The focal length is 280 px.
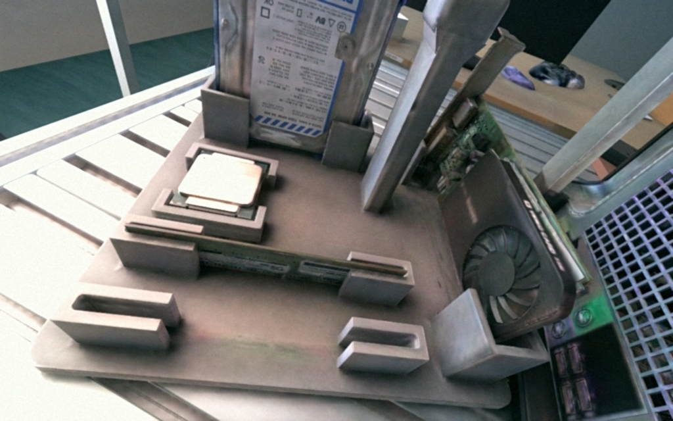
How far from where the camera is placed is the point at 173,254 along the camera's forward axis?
132mm

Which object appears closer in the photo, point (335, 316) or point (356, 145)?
point (335, 316)

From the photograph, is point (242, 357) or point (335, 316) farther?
point (335, 316)

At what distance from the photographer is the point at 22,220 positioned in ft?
0.493

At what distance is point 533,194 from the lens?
14.3cm

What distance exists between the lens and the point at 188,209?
0.158 m

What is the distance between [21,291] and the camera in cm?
12.9

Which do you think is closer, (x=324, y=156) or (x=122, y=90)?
(x=324, y=156)

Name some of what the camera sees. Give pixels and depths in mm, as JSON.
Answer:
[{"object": "green ram module", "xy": [294, 262], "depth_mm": 143}, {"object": "silver cpu", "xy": [231, 194], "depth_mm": 170}]

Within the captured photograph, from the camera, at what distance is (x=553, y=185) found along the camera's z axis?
7.83 inches

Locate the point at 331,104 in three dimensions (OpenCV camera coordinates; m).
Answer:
(-0.004, -0.077, 0.207)

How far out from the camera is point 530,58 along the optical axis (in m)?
1.366

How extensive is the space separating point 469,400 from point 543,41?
1.091 m

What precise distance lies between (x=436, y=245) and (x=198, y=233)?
15.9 cm

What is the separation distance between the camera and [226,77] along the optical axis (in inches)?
7.68

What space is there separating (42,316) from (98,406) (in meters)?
0.050

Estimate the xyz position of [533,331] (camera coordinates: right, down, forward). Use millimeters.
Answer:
(91, 56, 130)

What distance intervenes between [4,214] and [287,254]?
15.3 centimetres
